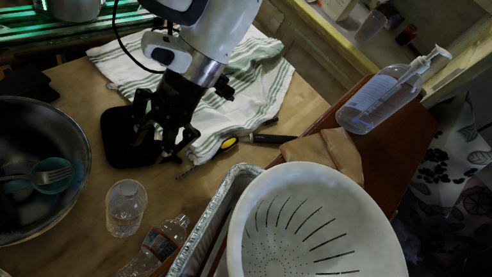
* **the clear pump bottle at x=378, y=102 real-world length (mm):** 203
* **the white colander at x=289, y=249 depth from viewpoint (mm):** 525
